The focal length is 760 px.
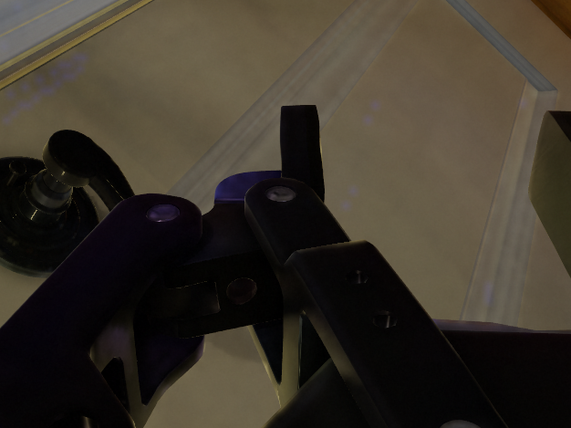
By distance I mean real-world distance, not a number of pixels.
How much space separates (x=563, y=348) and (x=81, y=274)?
0.063m

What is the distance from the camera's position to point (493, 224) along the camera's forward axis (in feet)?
2.125

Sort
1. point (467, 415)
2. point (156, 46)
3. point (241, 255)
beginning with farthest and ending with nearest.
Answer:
point (156, 46) → point (241, 255) → point (467, 415)

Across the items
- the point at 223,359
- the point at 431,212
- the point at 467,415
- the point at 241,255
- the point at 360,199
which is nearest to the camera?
the point at 467,415

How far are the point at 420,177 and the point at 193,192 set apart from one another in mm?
229

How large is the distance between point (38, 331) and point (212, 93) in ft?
1.391

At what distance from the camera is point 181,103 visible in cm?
47.8

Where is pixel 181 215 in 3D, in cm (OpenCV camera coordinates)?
(-1.6, 0.0, 11.5)

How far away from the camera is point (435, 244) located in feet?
1.855

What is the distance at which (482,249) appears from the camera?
0.606 metres

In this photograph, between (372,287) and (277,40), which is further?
(277,40)

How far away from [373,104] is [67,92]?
11.28 inches

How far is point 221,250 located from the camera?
0.117m

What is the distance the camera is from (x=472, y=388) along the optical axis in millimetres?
79

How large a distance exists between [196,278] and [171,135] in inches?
13.71

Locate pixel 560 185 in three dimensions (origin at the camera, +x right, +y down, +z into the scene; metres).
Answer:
(0.055, -0.006, 0.151)

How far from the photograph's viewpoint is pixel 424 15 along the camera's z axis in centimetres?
81.1

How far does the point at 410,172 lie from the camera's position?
603mm

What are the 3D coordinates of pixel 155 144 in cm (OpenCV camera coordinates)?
(-7.6, -4.1, 44.2)

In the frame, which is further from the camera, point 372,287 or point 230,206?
point 230,206

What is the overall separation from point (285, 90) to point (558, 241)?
434 millimetres

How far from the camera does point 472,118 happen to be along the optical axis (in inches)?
28.89

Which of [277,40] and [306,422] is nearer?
[306,422]
